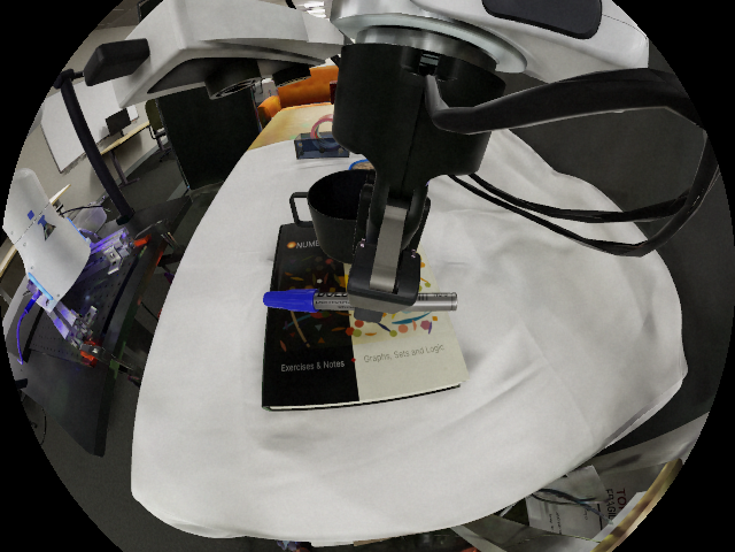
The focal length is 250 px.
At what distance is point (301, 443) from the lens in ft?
0.703

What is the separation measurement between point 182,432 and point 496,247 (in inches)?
21.02

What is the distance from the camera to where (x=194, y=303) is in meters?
0.326

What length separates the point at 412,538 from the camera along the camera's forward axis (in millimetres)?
531

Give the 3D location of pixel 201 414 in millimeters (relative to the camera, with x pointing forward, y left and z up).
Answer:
(222, 195, -163)

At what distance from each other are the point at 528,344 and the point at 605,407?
164 mm

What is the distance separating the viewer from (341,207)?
380mm

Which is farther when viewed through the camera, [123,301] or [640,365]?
[123,301]

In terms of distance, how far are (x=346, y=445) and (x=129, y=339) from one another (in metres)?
0.592

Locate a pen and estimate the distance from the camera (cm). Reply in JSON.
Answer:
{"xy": [322, 301], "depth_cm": 19.7}

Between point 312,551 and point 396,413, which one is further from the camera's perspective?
point 312,551

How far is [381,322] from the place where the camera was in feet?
0.912

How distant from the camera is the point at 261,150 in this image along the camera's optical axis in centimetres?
70.5

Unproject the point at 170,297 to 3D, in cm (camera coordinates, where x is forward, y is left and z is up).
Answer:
(33.2, 32.6, -3.5)

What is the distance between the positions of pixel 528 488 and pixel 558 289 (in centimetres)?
30.2

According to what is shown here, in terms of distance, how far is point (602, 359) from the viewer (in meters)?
0.249

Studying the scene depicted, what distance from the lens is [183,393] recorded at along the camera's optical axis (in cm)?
23.5

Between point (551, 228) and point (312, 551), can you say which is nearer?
point (551, 228)
